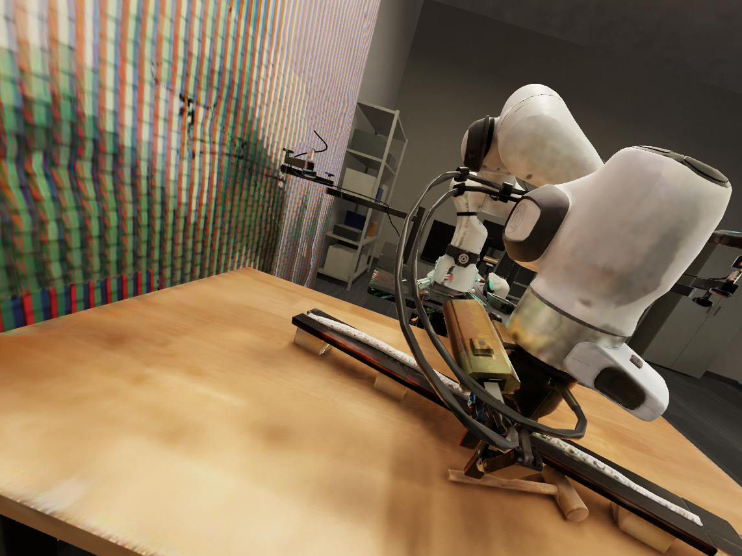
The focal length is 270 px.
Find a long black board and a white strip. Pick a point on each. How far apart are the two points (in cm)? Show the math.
Long black board: at (647, 526), depth ≈ 34.2 cm
White strip: at (568, 447), depth ≈ 37.3 cm
Difference in the image plane ≈ 11.2 cm
Depth difference = 37.3 - 34.2 = 3.1 cm
Total distance = sqrt(difference in the image plane^2 + depth difference^2) = sqrt(11.2^2 + 3.1^2) = 11.6 cm
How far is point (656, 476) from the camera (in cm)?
48.0
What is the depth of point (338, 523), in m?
0.263
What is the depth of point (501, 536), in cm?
30.0
